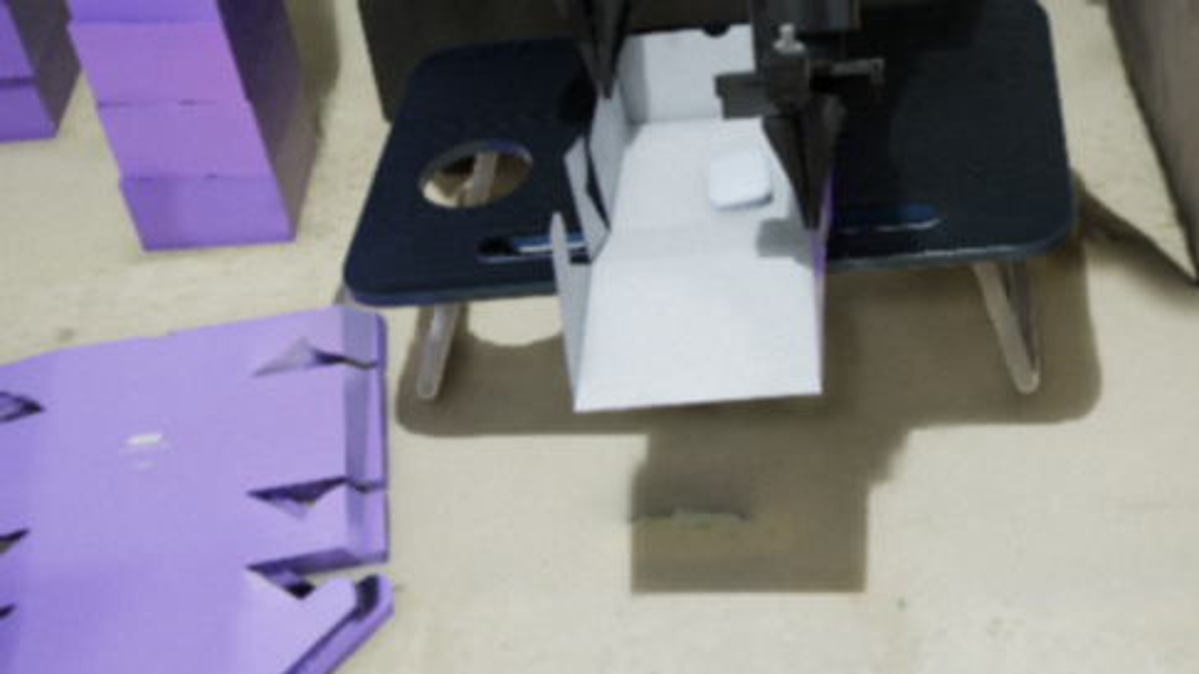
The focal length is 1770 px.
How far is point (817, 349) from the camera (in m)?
1.112
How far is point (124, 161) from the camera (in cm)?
156.1
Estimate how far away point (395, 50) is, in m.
1.614
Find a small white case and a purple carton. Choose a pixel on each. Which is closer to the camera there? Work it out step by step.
Small white case: pixel (746, 188), depth ~ 127.9 cm
Purple carton: pixel (198, 129), depth ~ 153.8 cm
Comparison: 127.9 < 153.8
Closer: small white case
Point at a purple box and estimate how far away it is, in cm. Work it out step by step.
Location: (233, 216)
Opposite edges: (140, 242), (315, 157)
Span in pixels = sqrt((315 - 140)**2 + (242 - 157)**2) = 195 px
Real span ~ 18.6 cm
Distance = focal length * real span / span in pixels = 1770 * 18.6 / 195 = 168.8 cm
